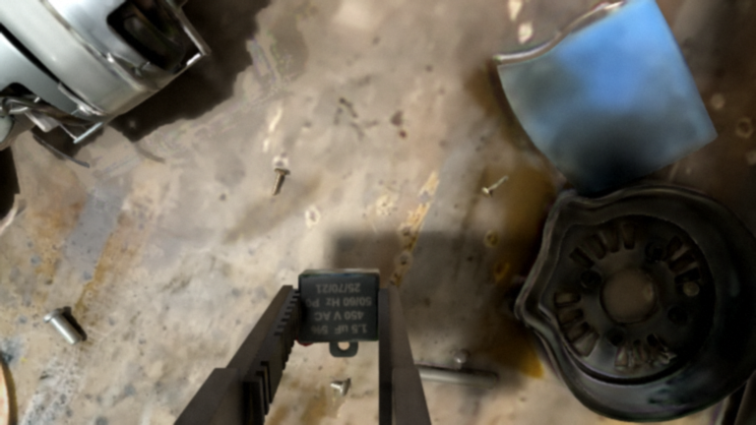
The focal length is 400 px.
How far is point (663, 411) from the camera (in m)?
0.205
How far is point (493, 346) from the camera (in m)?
0.223
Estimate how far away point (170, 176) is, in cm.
21.9
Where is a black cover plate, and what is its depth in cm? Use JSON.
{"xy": [715, 363], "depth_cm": 20.9}
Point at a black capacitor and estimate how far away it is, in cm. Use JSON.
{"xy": [354, 294], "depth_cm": 13.8}
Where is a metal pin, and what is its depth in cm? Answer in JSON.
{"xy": [450, 376], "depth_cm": 21.7}
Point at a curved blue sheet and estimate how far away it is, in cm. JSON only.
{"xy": [636, 89], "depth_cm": 19.6}
